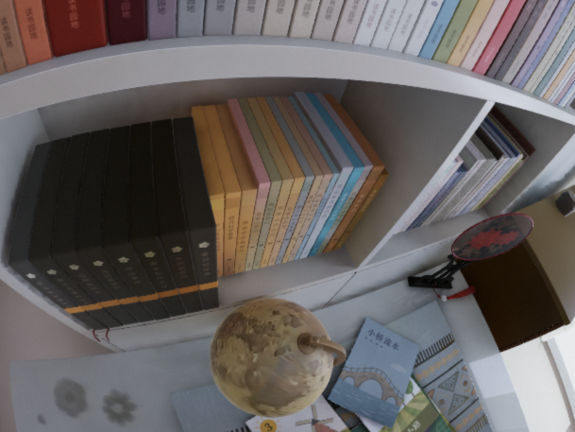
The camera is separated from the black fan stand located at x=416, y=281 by seven hundred thirty-nine millimetres.
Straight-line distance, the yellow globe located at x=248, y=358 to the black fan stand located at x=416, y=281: five hundred sixty-six millimetres.
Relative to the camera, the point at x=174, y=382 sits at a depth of five hundred five millimetres.
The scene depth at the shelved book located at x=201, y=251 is two hundred seventy-six millimetres.
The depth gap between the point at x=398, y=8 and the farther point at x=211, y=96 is two hundred forty-seven millimetres.
